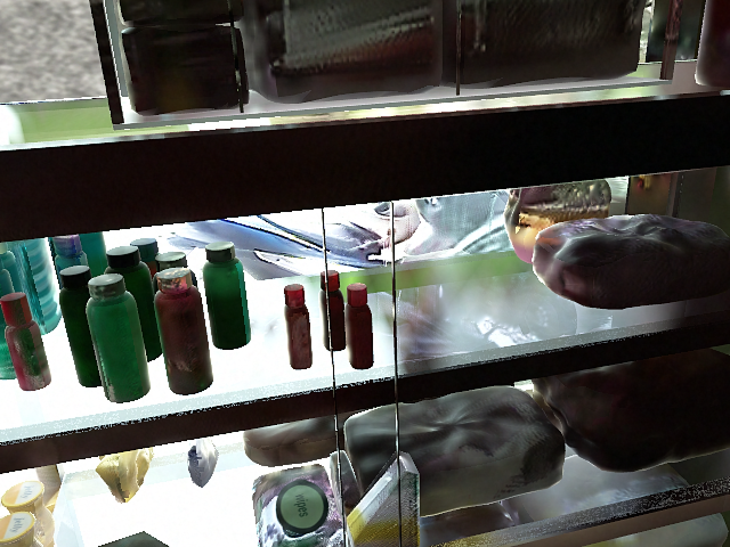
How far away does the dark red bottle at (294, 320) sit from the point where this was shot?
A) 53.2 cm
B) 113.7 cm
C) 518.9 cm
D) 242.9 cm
A)
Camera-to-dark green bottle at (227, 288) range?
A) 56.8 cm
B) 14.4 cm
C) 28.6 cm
A)
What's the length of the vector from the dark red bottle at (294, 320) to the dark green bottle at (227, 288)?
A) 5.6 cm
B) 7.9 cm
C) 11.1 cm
B)
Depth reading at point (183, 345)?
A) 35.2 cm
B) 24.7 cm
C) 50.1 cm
C)
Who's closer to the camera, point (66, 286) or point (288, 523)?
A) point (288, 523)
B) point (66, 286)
B)
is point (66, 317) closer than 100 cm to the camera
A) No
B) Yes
B)
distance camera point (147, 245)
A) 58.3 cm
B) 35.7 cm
A)
